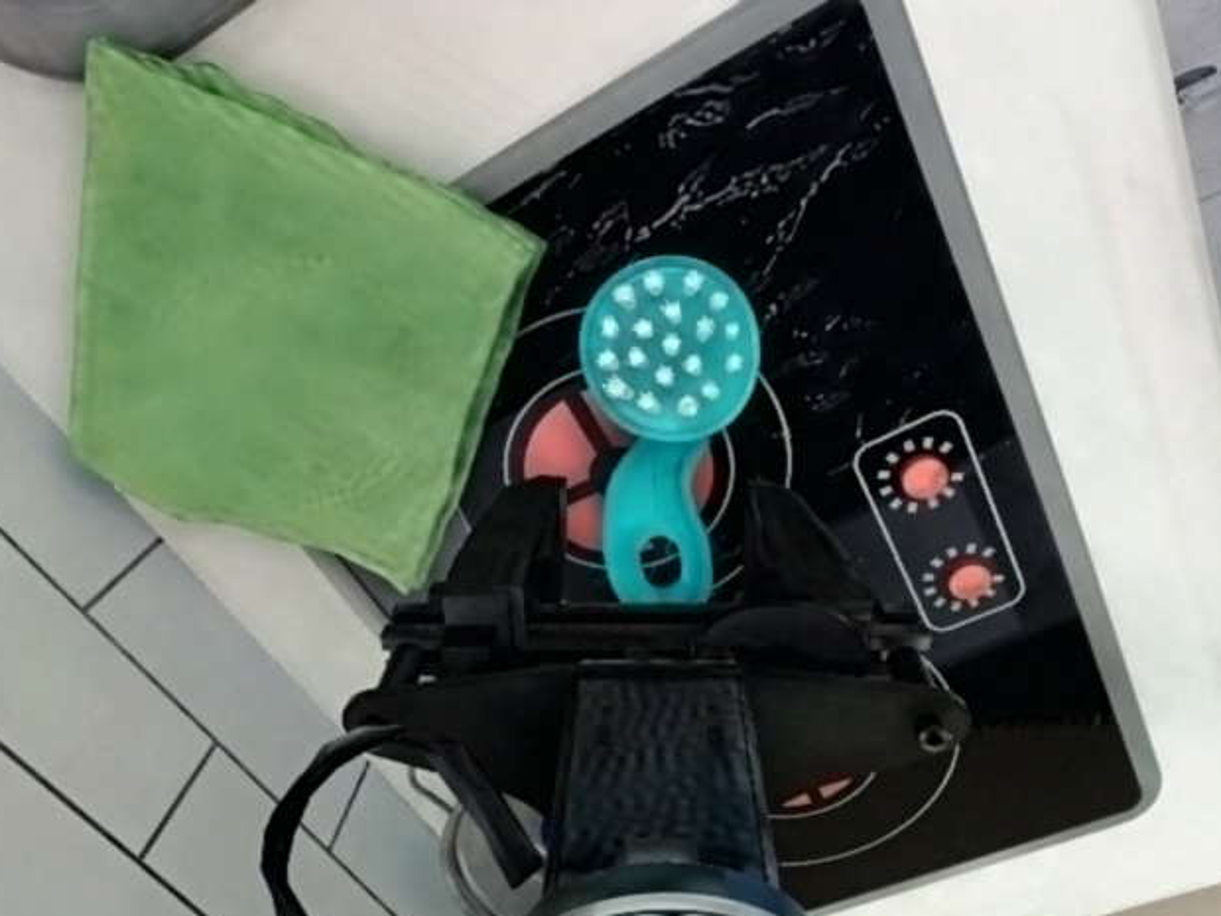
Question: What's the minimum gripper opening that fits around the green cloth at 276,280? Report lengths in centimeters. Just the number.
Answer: 10.0

